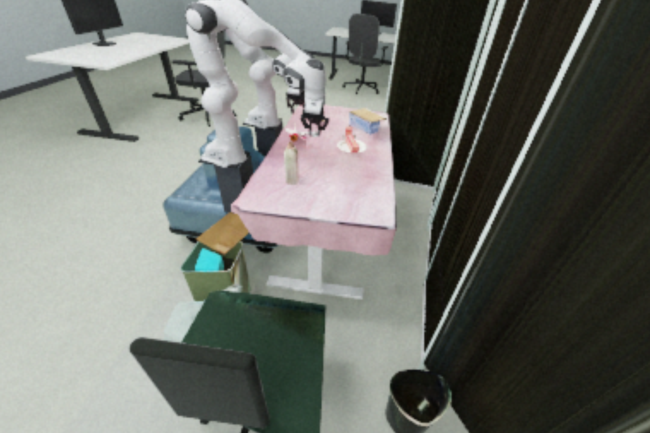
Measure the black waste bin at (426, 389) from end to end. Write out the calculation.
Real size ≈ 30.7 cm
Edges: (389, 424), (438, 374)
Size in pixels = √((438 − 389)² + (424 − 374)²) = 70 px
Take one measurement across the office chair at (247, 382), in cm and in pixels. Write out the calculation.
Real size ≈ 52.8 cm
Edges: (149, 378), (321, 386)
Size in pixels = √((321 − 149)² + (386 − 378)²) = 172 px
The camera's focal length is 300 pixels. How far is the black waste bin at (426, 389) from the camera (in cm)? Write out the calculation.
Distance = focal length × real size / size in pixels = 300 × 30.7 / 70 = 131.6 cm
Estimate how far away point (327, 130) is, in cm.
200.2
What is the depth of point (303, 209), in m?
1.334
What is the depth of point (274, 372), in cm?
107.4
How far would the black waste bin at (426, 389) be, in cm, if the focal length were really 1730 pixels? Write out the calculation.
Distance = focal length × real size / size in pixels = 1730 × 30.7 / 70 = 758.7 cm
